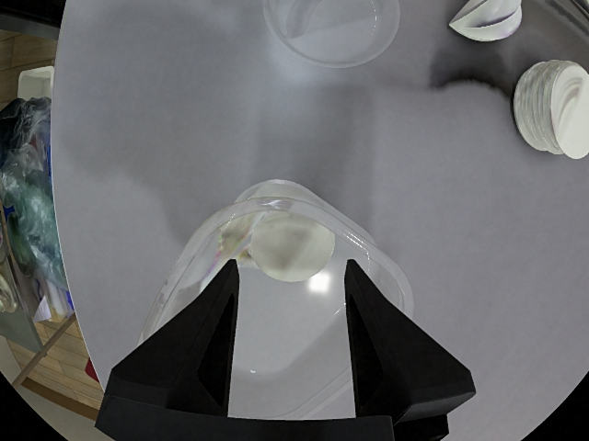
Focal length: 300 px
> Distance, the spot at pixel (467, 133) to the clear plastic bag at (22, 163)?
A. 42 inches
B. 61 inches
A
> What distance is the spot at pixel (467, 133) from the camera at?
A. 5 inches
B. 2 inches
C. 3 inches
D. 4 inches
A
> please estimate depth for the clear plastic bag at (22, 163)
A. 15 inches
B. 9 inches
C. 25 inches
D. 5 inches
C
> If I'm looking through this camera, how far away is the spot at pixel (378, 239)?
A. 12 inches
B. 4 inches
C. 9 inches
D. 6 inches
D
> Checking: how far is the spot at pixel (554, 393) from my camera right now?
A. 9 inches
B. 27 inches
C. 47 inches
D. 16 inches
A
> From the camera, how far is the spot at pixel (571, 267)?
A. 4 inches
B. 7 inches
B
